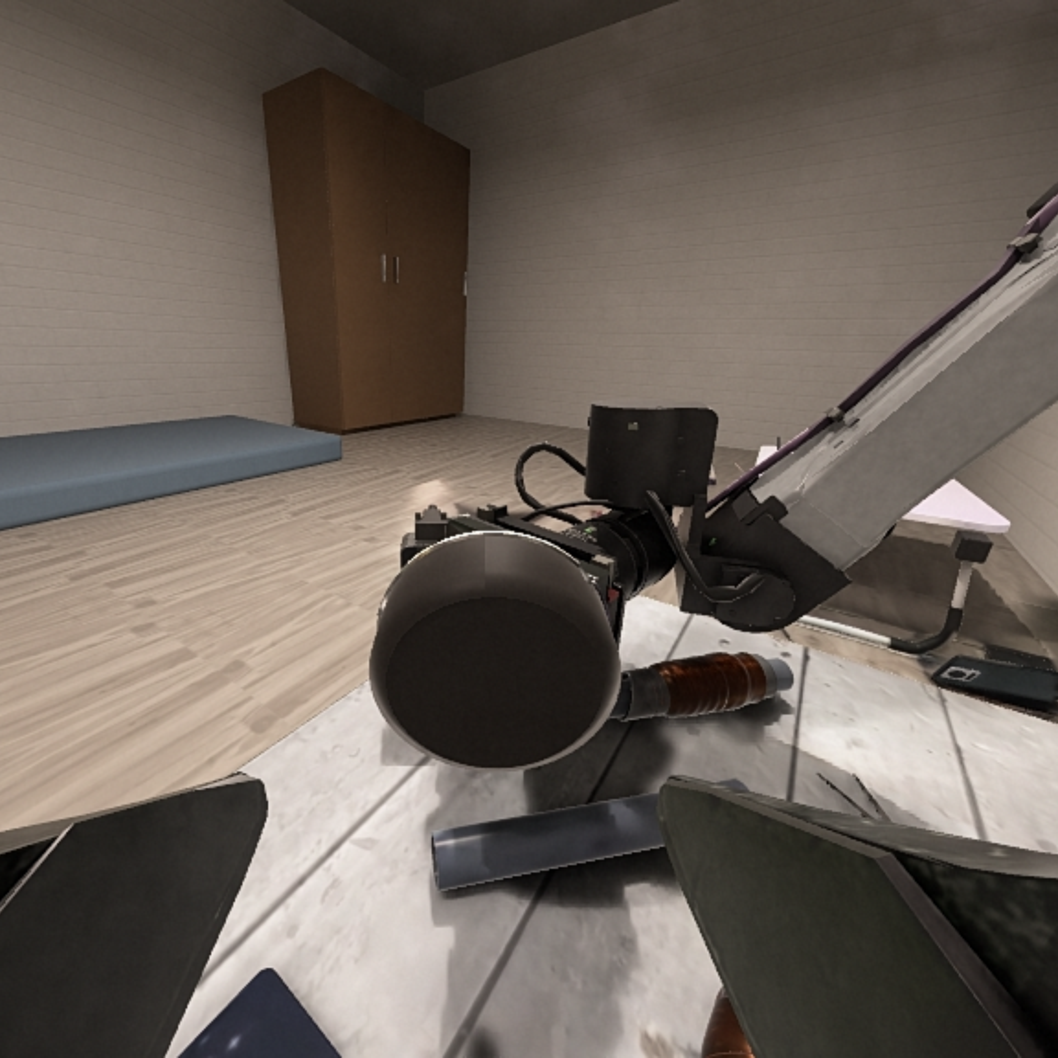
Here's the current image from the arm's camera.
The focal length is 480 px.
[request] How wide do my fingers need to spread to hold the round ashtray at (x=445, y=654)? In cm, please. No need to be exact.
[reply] 8 centimetres
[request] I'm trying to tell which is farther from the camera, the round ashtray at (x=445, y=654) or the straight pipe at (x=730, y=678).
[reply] the straight pipe
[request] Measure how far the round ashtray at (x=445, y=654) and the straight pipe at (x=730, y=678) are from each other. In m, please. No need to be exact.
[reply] 0.27 metres
